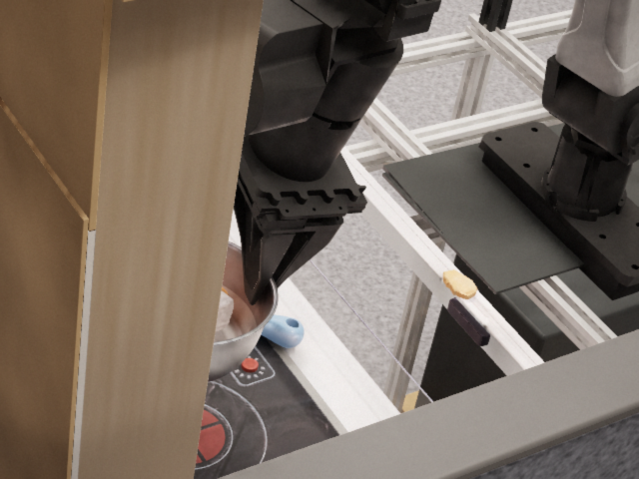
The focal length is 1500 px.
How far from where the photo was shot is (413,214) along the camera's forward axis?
230.6 centimetres

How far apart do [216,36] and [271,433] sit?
1.365 feet

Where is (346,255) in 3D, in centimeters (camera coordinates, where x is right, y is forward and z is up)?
(4.0, 220.3, -2.4)

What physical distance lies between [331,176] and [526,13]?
6.476ft

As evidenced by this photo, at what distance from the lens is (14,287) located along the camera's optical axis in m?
0.802

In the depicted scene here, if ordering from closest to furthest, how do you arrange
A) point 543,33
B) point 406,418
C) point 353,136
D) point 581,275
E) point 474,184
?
point 406,418
point 474,184
point 543,33
point 581,275
point 353,136

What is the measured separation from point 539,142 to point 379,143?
0.465 feet

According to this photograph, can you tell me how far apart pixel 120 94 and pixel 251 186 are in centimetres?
26.7

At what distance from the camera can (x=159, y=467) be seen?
84.1cm

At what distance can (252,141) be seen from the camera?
3.062 ft

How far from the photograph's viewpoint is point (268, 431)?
1018 mm

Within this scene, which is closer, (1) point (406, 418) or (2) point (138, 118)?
(2) point (138, 118)

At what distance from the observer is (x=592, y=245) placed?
1189 millimetres

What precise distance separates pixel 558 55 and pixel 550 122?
11.90 inches

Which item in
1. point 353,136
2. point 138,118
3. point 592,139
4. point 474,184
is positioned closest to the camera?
point 138,118

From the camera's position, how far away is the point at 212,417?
1.020 m

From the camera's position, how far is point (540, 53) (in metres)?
2.739

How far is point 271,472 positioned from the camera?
678 millimetres

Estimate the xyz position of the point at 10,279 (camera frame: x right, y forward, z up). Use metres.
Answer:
(-0.165, 0.804, -0.022)

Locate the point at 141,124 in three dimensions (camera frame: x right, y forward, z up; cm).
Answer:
(-8.0, 67.6, 5.2)

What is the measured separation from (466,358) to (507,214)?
50.4 centimetres

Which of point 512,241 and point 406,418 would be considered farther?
point 512,241

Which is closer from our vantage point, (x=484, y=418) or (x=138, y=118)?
(x=138, y=118)
